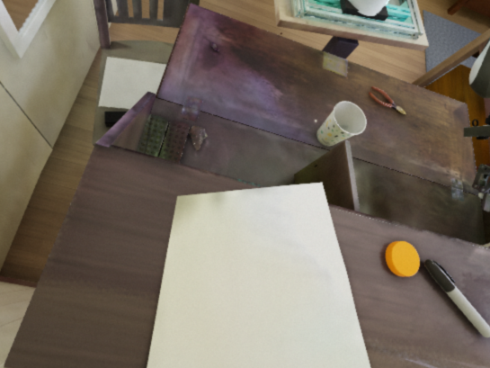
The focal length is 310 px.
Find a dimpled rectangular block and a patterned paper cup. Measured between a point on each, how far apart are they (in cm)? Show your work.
Dimpled rectangular block: pixel (173, 146), depth ≈ 70.1 cm
Patterned paper cup: pixel (336, 127), depth ≈ 73.9 cm
Gap in the image plane ≈ 38.3 cm
Depth gap = 73.9 − 70.1 = 3.8 cm
Distance = √(gap in the image plane² + depth gap²) = √(38.3² + 3.8²) = 38.5 cm
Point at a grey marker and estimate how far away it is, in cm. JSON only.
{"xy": [468, 313], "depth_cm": 47.7}
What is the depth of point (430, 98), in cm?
101.4
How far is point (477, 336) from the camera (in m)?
0.484
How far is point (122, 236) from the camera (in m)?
0.400
